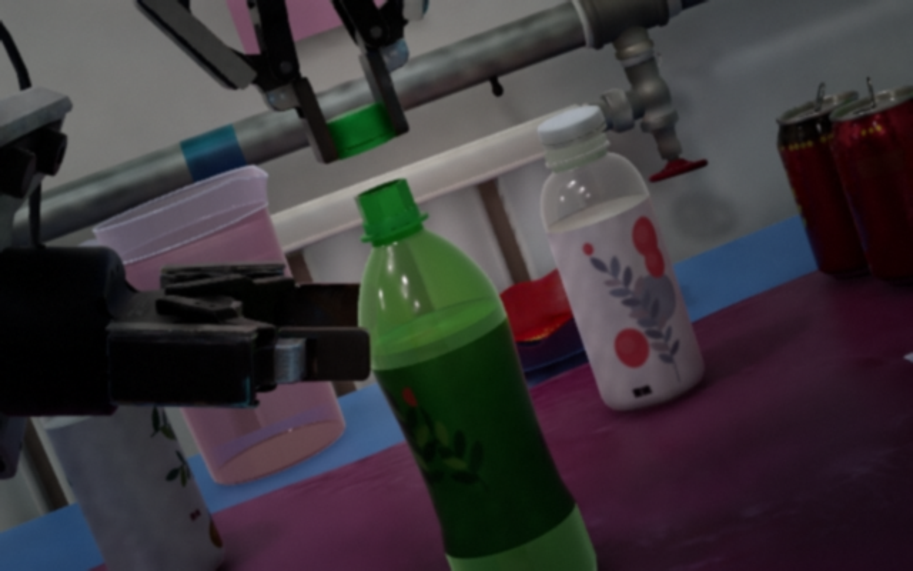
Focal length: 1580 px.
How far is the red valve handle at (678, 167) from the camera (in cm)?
128.5
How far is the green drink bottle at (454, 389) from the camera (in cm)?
69.7
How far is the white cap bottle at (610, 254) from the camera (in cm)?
92.4
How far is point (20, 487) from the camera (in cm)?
127.4
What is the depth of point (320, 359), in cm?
64.7
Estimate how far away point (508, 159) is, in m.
1.274
